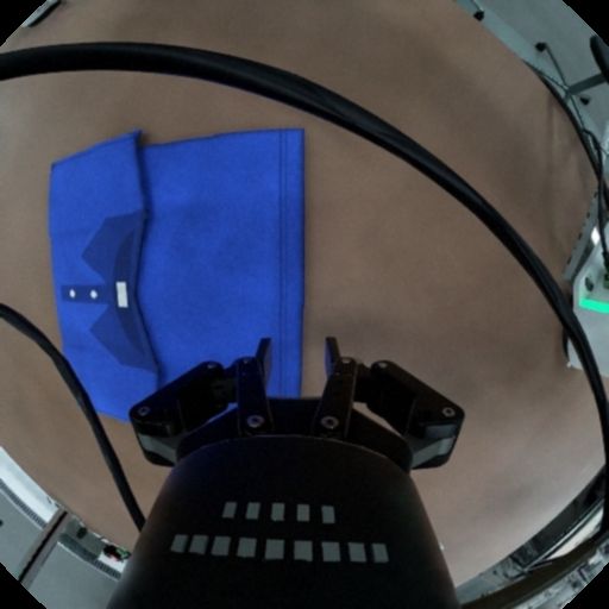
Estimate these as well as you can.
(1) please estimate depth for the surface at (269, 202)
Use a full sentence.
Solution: Looking through the camera, the surface at (269, 202) is about 20.9 centimeters away.
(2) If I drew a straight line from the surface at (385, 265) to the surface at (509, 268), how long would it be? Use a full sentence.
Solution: Measured in 3D, the distance from the surface at (385, 265) to the surface at (509, 268) is 14.0 centimeters.
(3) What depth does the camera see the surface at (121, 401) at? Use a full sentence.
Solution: In camera coordinates, the surface at (121, 401) has a depth of 24.7 centimeters.
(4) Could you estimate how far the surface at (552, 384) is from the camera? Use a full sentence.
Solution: Measured from the camera, the surface at (552, 384) is 26.0 centimeters away.
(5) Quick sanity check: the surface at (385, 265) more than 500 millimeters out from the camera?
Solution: no
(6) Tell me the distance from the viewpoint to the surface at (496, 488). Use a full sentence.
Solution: From the viewpoint of this photo, the surface at (496, 488) is 30.8 centimeters away.
